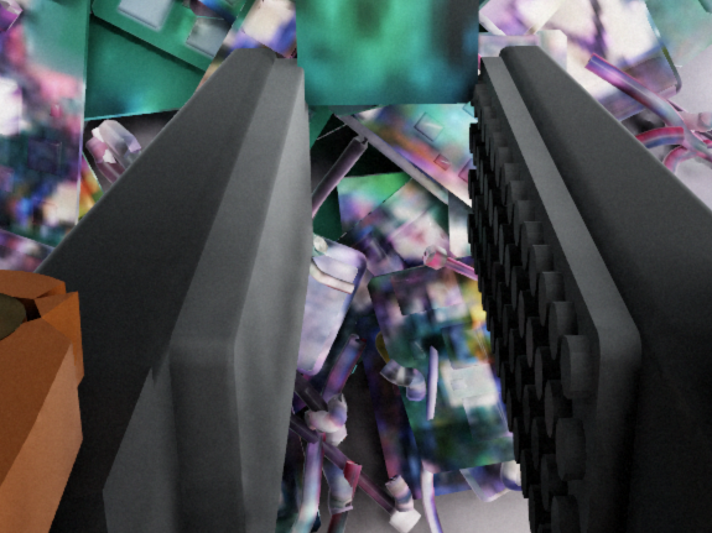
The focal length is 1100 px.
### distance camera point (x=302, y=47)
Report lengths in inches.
4.1 in.

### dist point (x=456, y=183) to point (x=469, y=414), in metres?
0.034 m.

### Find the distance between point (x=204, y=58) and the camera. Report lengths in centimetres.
16.4 cm.

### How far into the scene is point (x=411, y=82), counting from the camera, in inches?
4.1 in.

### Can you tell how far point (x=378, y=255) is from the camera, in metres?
0.165 m.

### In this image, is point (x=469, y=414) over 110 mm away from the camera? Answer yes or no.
Yes.

